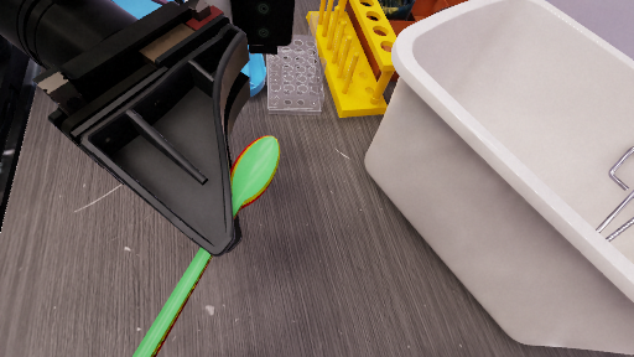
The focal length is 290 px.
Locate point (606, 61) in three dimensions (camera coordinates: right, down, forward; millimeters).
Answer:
(293, -118, 299)

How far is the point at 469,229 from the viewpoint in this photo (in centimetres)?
27.9

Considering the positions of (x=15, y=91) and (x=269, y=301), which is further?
(x=15, y=91)

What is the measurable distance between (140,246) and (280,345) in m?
0.175

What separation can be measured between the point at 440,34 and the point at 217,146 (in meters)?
0.243

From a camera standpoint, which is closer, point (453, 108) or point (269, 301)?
point (453, 108)

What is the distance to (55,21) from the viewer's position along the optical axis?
0.151 meters

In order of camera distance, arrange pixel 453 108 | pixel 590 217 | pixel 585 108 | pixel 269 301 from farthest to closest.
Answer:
1. pixel 590 217
2. pixel 585 108
3. pixel 269 301
4. pixel 453 108

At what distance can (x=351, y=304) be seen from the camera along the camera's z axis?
0.311 m

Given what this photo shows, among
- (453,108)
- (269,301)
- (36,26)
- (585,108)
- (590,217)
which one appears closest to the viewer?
(36,26)

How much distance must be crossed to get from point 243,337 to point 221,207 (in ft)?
0.645

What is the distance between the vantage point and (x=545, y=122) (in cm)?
36.2

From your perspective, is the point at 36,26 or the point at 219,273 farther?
the point at 219,273

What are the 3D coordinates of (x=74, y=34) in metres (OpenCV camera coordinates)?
(-0.123, -0.073, 0.149)

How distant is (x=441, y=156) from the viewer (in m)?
0.262

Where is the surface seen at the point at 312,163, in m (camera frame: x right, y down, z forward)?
(-0.006, -0.020, 0.388)

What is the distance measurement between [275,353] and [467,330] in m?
0.205

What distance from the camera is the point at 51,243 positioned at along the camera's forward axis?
0.963ft

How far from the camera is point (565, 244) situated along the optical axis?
0.677 feet

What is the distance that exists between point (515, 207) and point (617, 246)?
25.0 cm

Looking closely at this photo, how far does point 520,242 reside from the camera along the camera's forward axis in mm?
238

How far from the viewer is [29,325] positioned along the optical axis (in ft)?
0.853

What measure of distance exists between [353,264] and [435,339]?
0.111 meters
